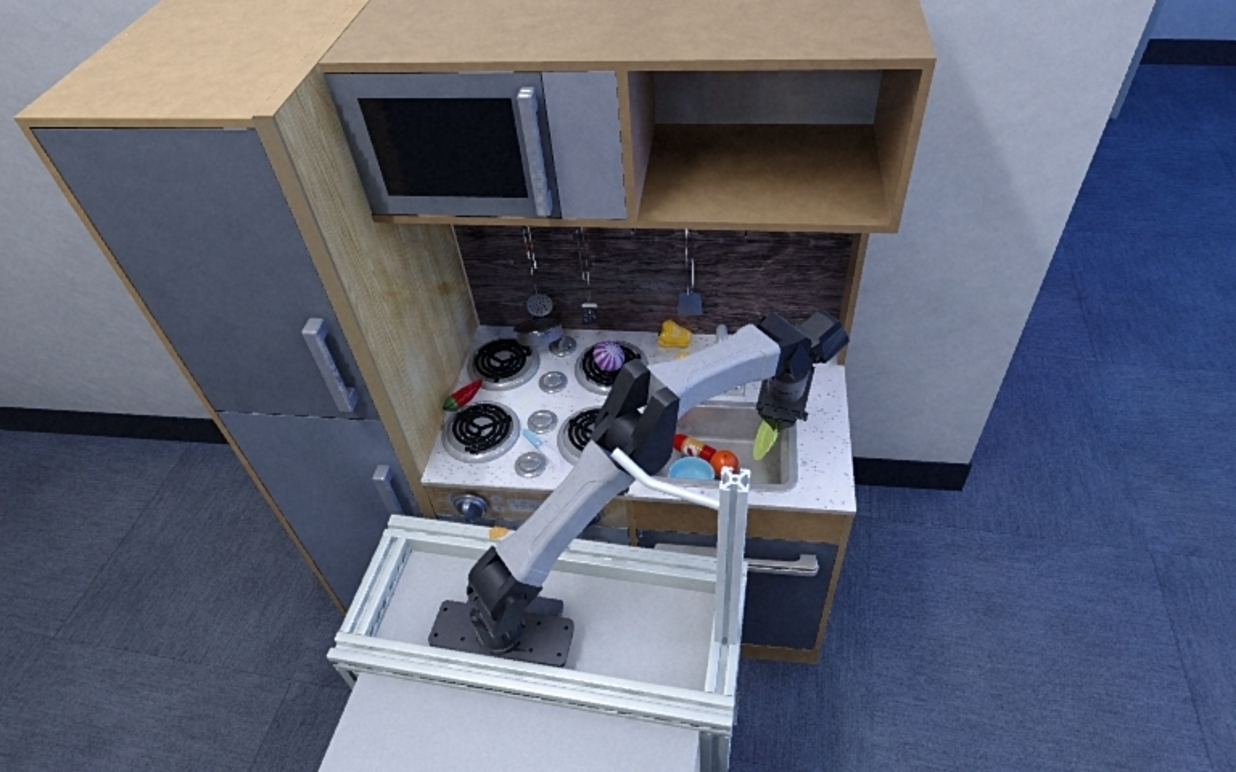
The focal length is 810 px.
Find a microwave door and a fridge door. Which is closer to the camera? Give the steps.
Microwave door: pixel (446, 134), depth ≈ 101.3 cm
Fridge door: pixel (346, 510), depth ≈ 146.1 cm
Compare the depths: 101.3 < 146.1
Closer: microwave door
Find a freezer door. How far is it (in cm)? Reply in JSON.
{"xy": [193, 187], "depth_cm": 96.3}
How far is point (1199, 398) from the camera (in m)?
2.08
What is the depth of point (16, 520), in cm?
206.9
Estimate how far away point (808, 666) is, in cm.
166.3
